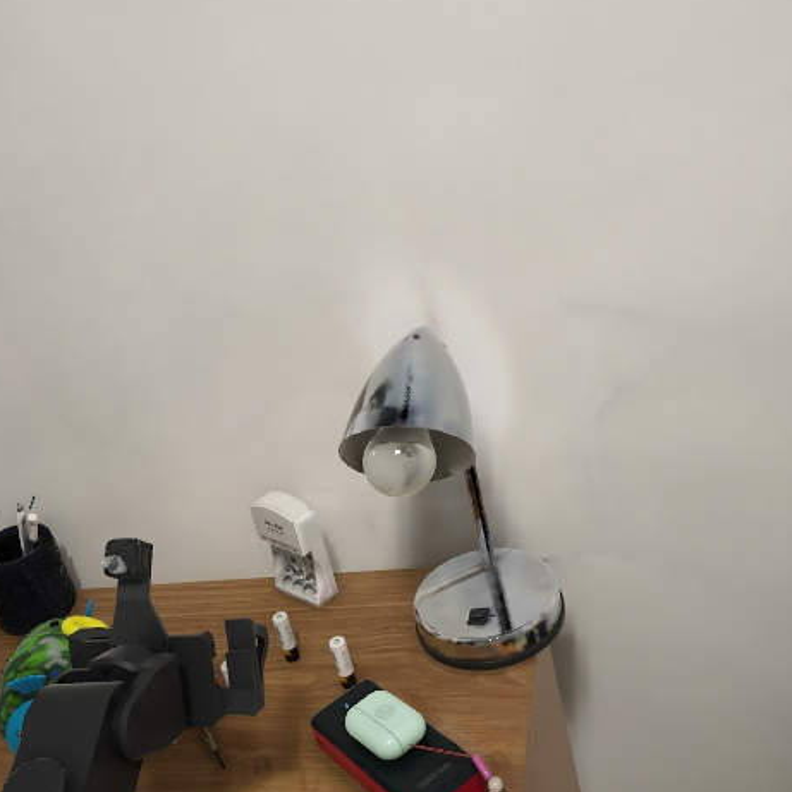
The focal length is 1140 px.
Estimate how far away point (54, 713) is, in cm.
72.2
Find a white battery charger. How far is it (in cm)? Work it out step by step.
Pixel: (299, 542)
Edges: (276, 491), (311, 604)
Apparent span = √((311 − 276)² + (604 − 491)²) = 118 px
Real span ≈ 11.8 cm
Distance = focal length × real span ÷ apparent span = 1140 × 11.8 ÷ 118 = 114.0 cm
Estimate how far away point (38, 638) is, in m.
1.002
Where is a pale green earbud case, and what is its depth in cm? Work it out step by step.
Pixel: (378, 710)
Edges: (357, 703), (415, 747)
Apparent span = √((415 − 357)² + (747 − 703)²) = 73 px
Real span ≈ 5.9 cm
Distance = focal length × real span ÷ apparent span = 1140 × 5.9 ÷ 73 = 92.1 cm
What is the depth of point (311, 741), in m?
0.970
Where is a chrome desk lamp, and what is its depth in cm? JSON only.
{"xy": [404, 413], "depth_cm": 85.5}
